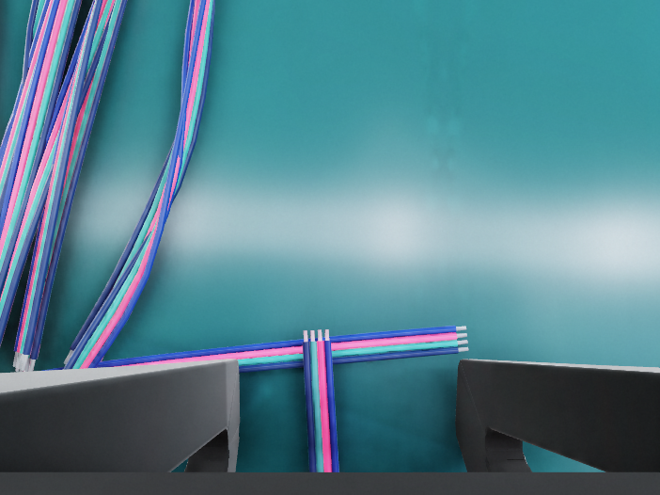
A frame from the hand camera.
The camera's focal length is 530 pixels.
Is moving up or moving down in the wrist cam view what aims the gripper at the spot at pixel (199, 93)? Answer: Shift up.
Test item: indicate whether the spot at pixel (71, 78) is located left or right of the gripper. Answer: I'd say left.
2 inches forward along the gripper axis — would that still leave it short of the spot at pixel (71, 78)? Answer: no
